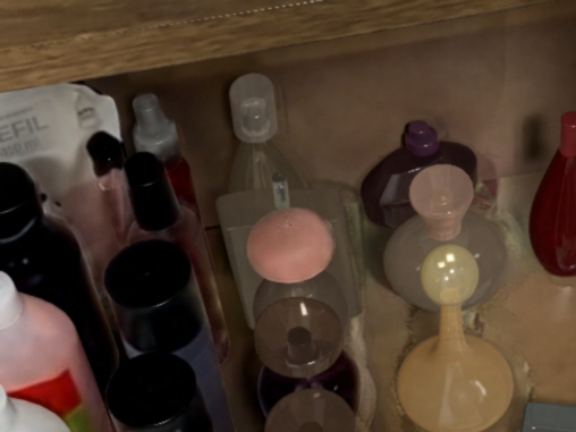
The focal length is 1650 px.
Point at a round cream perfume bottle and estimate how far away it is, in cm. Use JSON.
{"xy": [476, 387], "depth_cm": 103.4}
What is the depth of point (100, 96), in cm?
99.3
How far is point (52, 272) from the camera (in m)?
0.996
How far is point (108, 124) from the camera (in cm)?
101.1
